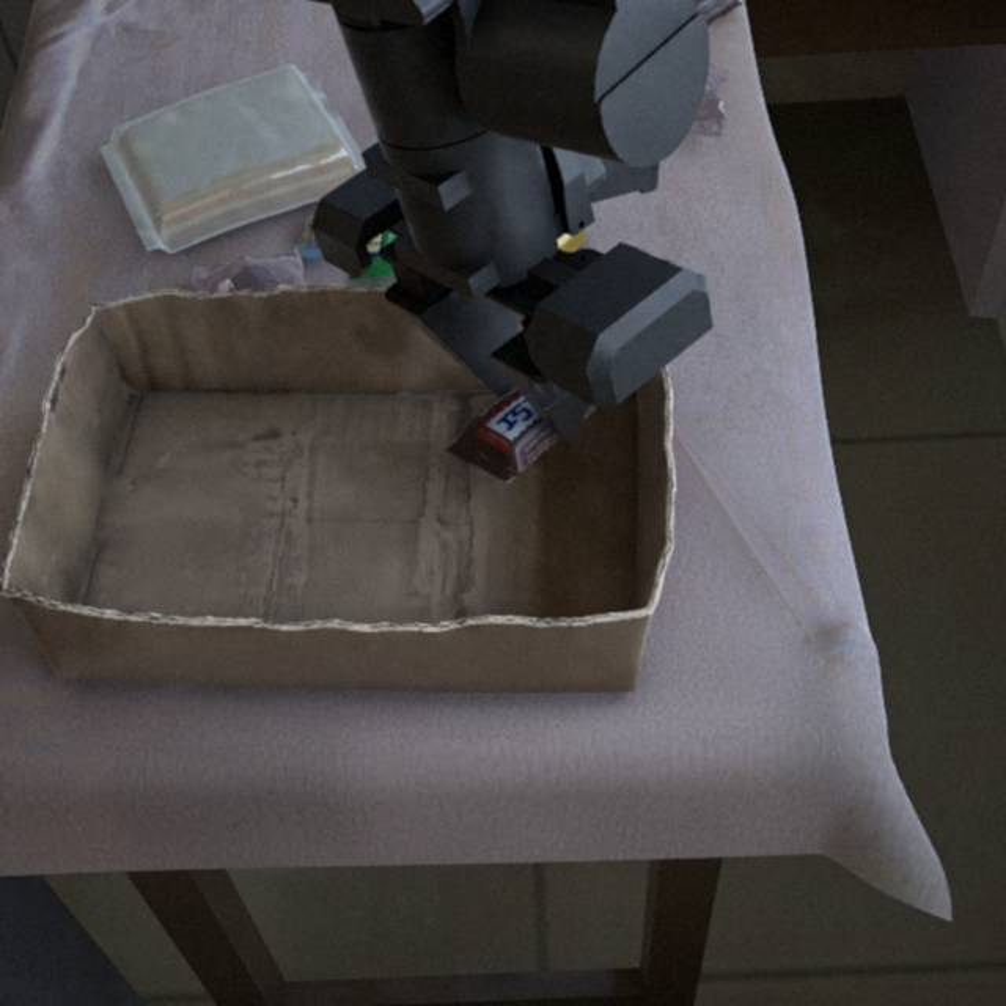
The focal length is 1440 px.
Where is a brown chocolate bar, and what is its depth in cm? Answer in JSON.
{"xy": [497, 439], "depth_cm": 61.0}
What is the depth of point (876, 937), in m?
1.255
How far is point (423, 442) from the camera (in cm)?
67.7
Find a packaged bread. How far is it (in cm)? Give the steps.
Pixel: (219, 181)
Edges: (122, 195), (340, 117)
Size in the image = √((340 - 122)² + (195 - 117)²) = 232 px
Real size ≈ 12.8 cm
Depth = focal length · real size / size in the image = 1440 · 12.8 / 232 = 79.4 cm
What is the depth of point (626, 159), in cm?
45.3
